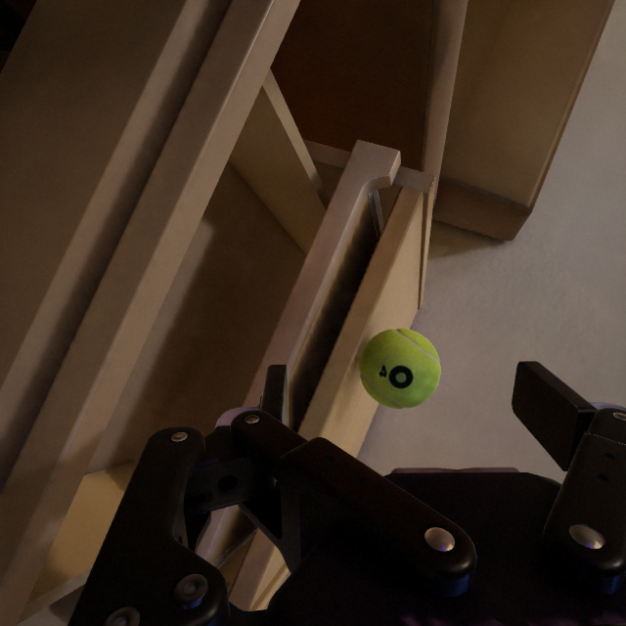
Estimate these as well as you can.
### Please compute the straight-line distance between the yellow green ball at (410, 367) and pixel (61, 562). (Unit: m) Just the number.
0.261

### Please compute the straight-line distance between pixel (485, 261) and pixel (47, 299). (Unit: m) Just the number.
0.829

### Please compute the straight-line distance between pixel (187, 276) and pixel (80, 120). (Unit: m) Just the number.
0.206

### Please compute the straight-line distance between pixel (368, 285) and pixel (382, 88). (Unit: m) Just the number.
0.219

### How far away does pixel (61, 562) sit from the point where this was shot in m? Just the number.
0.254

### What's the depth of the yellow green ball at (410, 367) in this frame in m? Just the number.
0.312

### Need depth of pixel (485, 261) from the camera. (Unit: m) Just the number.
0.854

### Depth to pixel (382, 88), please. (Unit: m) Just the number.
0.415

